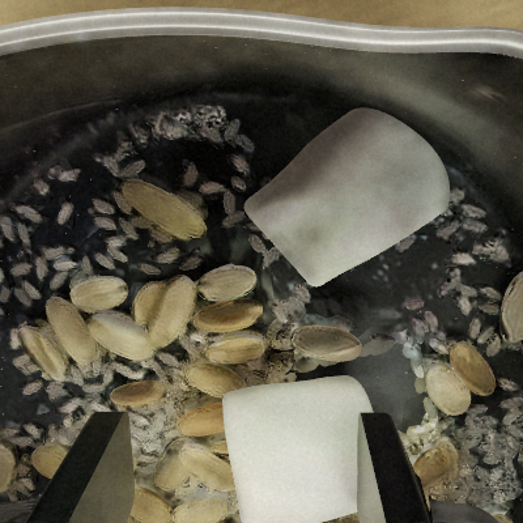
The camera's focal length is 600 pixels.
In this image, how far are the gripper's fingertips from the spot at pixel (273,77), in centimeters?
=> About 7.7 cm
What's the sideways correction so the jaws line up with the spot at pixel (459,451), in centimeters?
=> Right by 5.3 cm
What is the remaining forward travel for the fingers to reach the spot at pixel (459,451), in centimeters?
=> About 2.1 cm
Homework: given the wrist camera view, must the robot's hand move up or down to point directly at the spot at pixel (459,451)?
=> Down
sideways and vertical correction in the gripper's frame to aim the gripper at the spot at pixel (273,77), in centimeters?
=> Right by 0.6 cm; up by 7.6 cm
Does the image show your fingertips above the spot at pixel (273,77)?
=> No
